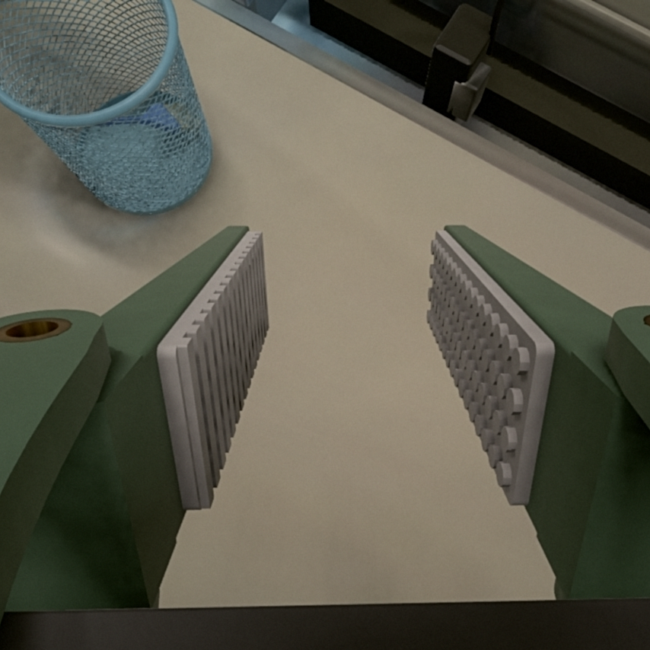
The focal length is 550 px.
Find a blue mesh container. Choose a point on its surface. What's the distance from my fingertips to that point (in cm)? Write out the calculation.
Where the fingertips would meet: pixel (347, 281), depth ≈ 12.1 cm
Blue mesh container: pixel (119, 166), depth ≈ 27.8 cm
Ahead = object depth − fingertip depth = 27.8 − 12.1 = 15.7 cm
Right of the fingertips ≈ -11.7 cm
Down from the fingertips ≈ -8.9 cm
Total distance = √(ahead² + right² + down²) = √(15.7² + (-11.7)² + (-8.9)²) = 21.5 cm
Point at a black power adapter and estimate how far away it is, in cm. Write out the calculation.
Location: (453, 72)
Opposite edges: (431, 53), (490, 74)
Span in the image = √((490 − 431)² + (74 − 53)²) = 63 px
Physical span ≈ 4.3 cm
Distance = focal length × physical span ÷ span in the image = 550 × 4.3 ÷ 63 = 37.5 cm
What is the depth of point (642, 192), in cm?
42.7
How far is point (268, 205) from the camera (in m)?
0.336
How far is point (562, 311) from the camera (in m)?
0.065
